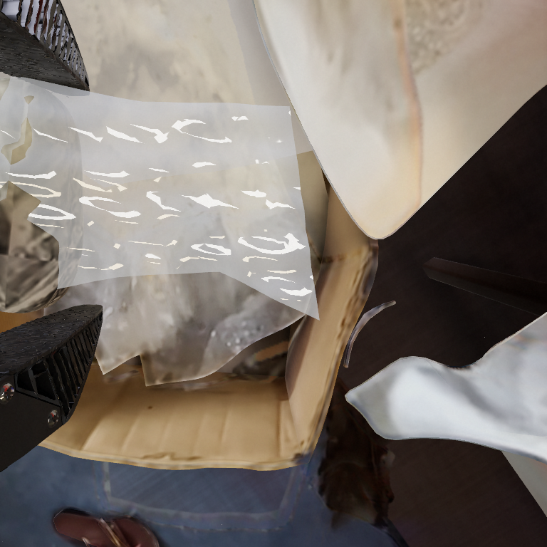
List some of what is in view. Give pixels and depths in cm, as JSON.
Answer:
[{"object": "flip flop", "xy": [129, 525], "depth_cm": 99.8}]

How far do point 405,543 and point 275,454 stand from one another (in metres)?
0.943

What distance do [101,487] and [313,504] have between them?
0.479 metres

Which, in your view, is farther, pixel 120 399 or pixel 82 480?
pixel 82 480

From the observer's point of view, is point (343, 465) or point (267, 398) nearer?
point (267, 398)

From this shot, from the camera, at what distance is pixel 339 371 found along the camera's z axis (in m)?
0.987

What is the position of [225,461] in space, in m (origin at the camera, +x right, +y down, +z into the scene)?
(-0.033, 0.130, 0.310)

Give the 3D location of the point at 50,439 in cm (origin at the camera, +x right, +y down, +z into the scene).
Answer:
(-15.3, 11.4, 30.7)

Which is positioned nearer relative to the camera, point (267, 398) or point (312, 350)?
point (312, 350)

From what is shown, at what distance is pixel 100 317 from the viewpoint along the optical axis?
0.180 m

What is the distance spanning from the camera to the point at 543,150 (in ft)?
3.085

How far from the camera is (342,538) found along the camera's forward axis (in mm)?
1043

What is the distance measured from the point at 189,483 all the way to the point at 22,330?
3.191 feet

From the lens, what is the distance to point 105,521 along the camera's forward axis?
995 millimetres

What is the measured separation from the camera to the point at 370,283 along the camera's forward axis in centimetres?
29.0

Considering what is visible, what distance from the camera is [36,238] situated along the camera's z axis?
15.7cm

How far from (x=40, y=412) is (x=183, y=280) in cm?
22.4

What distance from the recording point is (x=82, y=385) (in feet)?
0.517
